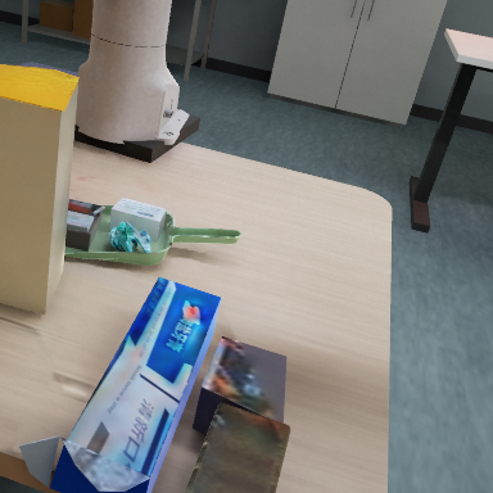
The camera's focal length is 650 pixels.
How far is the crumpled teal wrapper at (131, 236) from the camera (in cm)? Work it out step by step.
True size ≈ 4.5 cm
Edge pixels: (109, 235), (149, 237)
Size in the image = √((149 − 109)² + (237 − 235)²) = 40 px
Depth = focal length × true size ÷ size in the image = 650 × 4.5 ÷ 40 = 73.1 cm
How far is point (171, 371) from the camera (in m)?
0.493
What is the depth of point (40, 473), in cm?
42.7
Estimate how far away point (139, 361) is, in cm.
49.7
